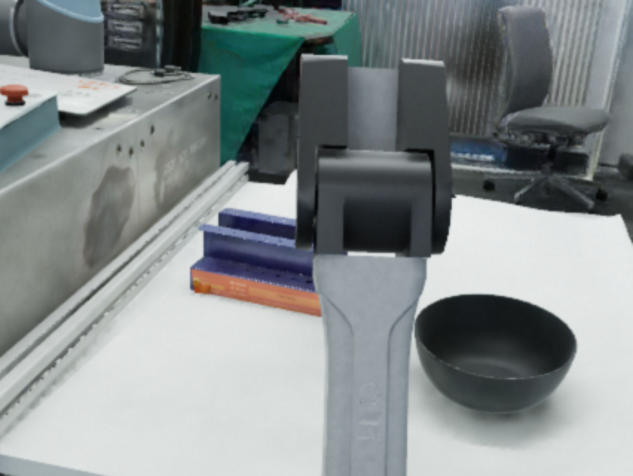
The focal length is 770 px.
(1) Please tell me the depth of the black bowl located at x=489, y=350 as seen from the camera. Tell me briefly.
Solution: 88.6 centimeters from the camera.
(2) Q: distance between pixel x=511, y=313 and the black bowl located at x=489, y=350? Tell me briefly.
Solution: 5.0 centimeters
(3) How much is the distance from pixel x=195, y=396 to pixel x=507, y=247? Tell me briefly.
Solution: 62.0 centimeters
(4) Checking: how far is pixel x=511, y=313 from my camera right now? Tell me briefly.
Solution: Maybe 88.0 centimeters.
